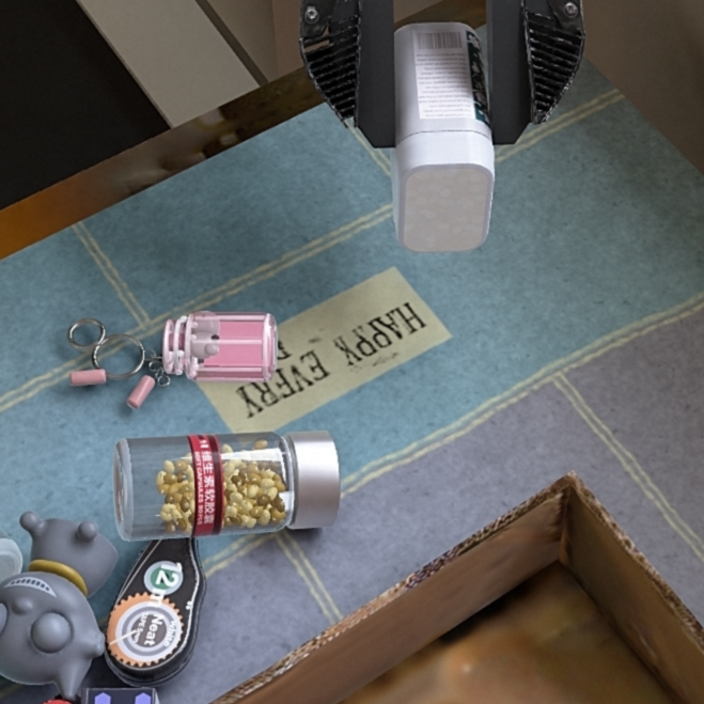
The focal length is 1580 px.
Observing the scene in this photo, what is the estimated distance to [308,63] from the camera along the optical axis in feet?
2.110

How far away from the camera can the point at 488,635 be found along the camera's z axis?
0.660m

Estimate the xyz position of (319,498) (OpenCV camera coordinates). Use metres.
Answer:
(-0.014, 0.062, 0.669)

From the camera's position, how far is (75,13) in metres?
1.307

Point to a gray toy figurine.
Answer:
(58, 629)

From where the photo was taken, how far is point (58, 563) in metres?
0.654

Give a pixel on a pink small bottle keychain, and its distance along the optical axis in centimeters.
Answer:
(228, 339), 71.9 centimeters

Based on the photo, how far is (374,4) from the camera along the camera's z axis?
0.642 meters

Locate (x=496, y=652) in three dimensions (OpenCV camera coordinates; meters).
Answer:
(0.060, 0.124, 0.655)

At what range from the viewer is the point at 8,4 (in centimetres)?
130.4

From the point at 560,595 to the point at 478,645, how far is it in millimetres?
42

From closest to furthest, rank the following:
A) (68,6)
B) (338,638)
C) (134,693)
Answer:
(338,638) → (134,693) → (68,6)

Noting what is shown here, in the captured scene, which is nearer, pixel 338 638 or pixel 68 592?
pixel 338 638

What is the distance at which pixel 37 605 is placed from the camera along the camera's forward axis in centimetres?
63.8

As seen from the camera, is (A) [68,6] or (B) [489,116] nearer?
(B) [489,116]

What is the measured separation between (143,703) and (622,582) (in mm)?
196

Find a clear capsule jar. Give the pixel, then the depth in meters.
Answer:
(201, 469), 0.656 meters

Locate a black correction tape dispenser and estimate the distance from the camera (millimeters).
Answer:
(156, 648), 650 millimeters

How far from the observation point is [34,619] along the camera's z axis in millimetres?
637

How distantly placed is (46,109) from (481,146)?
2.195ft

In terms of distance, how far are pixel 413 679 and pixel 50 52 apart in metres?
0.777
